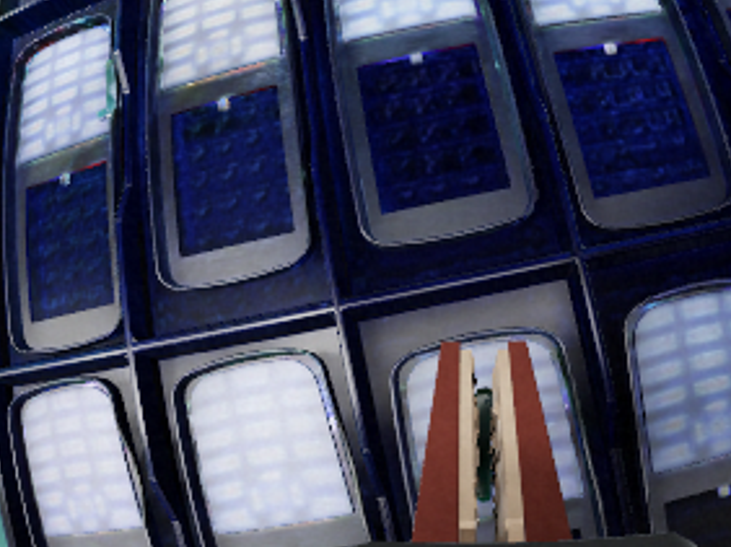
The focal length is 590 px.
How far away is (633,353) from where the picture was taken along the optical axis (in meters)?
0.152

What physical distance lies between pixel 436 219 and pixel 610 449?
0.266 ft

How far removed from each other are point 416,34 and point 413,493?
0.453 ft

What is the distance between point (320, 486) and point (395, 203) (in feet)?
0.276

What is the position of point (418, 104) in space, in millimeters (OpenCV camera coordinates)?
(15, -51, 176)

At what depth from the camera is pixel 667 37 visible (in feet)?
0.534

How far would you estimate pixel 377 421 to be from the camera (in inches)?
6.46

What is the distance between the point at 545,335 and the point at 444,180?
0.176ft

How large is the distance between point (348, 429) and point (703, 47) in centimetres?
16.5

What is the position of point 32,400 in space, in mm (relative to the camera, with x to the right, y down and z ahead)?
(-118, 44, 184)

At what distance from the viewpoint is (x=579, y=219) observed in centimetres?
16.2

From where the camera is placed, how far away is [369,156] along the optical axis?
0.174 metres

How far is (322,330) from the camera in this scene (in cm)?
17.1

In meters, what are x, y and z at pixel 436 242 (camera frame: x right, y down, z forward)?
(0.020, -0.009, 0.163)

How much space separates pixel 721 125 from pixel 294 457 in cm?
15.9

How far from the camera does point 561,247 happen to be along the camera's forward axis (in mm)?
160

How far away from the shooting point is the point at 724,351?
145mm

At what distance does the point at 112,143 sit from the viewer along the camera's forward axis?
185 millimetres
